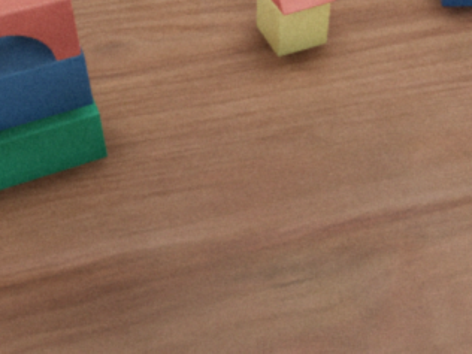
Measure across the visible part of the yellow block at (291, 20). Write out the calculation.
Real size ≈ 3.8 cm
Opposite edges: (256, 20), (328, 20)
Size in pixels = 328 − 256 = 72 px
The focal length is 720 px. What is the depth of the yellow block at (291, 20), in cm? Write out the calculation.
Distance = focal length × real size / size in pixels = 720 × 3.8 / 72 = 38.0 cm
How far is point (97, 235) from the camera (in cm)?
30.2
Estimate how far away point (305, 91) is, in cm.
35.7
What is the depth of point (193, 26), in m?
0.399
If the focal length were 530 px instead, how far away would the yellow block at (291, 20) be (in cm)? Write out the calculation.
Distance = focal length × real size / size in pixels = 530 × 3.8 / 72 = 28.0 cm
